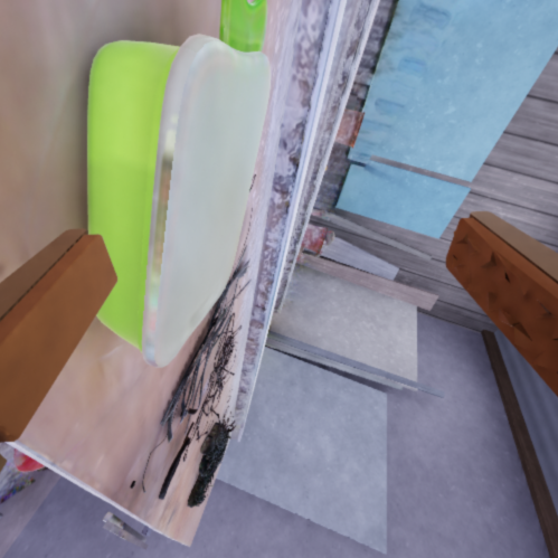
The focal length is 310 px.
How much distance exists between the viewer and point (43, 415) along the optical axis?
6.91 inches

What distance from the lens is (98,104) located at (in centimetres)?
11.9

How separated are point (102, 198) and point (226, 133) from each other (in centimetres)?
6.5

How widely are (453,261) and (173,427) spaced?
1.647 ft

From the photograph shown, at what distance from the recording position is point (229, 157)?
0.16 meters

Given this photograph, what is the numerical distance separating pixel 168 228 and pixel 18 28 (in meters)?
0.08

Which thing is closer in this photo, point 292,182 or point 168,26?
point 168,26

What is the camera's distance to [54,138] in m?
0.12

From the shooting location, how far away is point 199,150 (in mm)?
122

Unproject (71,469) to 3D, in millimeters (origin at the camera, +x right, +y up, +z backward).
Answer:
(-147, -130, -227)

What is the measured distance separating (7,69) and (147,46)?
48 millimetres

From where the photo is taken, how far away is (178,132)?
106 mm

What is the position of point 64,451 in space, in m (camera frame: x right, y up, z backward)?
(-0.141, -0.110, -0.210)

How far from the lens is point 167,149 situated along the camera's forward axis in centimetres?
10.8

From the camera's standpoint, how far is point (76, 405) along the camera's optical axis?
0.670 feet

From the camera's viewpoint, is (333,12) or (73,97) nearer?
(73,97)

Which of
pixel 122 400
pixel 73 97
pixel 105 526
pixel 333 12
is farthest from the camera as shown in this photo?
pixel 105 526
